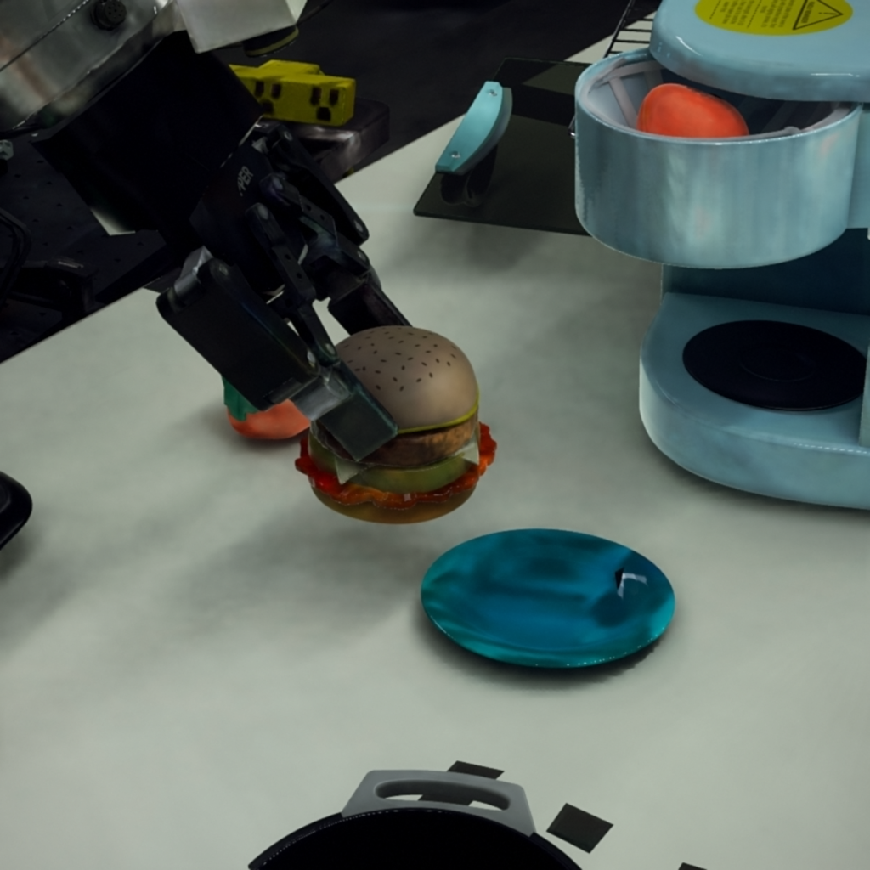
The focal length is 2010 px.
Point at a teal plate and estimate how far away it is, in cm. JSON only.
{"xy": [541, 591], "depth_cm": 83.8}
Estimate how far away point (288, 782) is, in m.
0.742
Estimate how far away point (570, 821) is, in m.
0.721
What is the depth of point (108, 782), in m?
0.743
